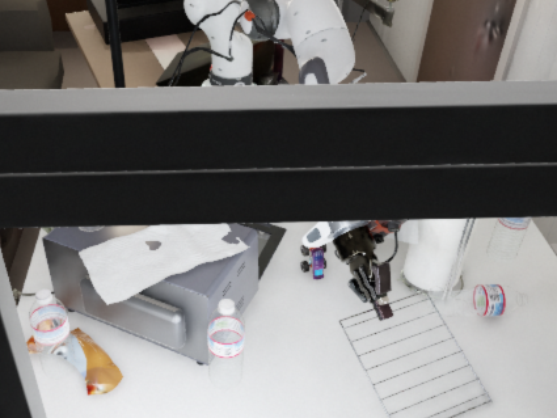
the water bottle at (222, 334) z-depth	1059 millimeters
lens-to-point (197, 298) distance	1074 millimeters
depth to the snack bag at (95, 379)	1129 millimeters
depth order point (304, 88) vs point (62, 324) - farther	point (62, 324)
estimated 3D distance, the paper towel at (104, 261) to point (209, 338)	232 millimeters
